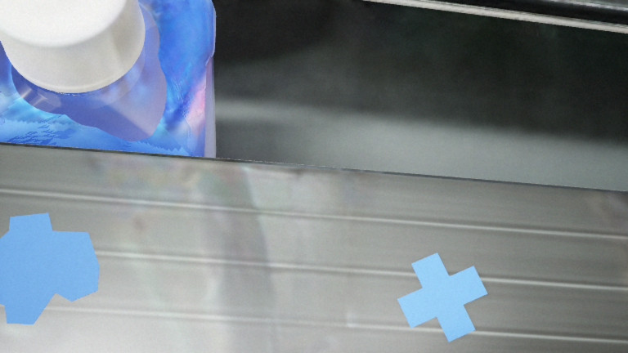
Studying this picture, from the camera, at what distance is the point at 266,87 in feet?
1.247

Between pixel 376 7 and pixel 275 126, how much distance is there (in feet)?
0.342

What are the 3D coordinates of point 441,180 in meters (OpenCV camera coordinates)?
(0.039, 0.001, 0.203)

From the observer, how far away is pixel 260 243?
0.189 m

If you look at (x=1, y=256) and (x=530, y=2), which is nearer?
(x=1, y=256)

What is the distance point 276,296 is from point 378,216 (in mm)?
38

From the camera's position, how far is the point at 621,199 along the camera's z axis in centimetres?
20.8

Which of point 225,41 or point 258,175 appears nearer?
point 258,175

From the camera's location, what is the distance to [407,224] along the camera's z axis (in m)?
0.196

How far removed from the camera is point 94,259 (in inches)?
7.12

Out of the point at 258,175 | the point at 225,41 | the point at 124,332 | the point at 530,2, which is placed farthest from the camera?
the point at 225,41

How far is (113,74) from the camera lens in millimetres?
190

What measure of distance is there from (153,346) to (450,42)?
29.4 cm

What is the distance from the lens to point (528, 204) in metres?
0.203

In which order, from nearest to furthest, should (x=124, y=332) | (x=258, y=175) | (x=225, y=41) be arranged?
1. (x=124, y=332)
2. (x=258, y=175)
3. (x=225, y=41)

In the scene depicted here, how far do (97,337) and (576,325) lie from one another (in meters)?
0.135

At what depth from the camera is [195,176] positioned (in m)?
0.193

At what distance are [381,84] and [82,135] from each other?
22.2 centimetres

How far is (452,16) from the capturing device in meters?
0.414

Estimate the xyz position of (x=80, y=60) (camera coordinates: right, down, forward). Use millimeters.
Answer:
(-63, -31, 177)

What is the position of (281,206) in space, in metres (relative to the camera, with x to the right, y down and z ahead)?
(-0.009, 0.009, 0.193)

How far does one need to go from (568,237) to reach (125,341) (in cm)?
13.3
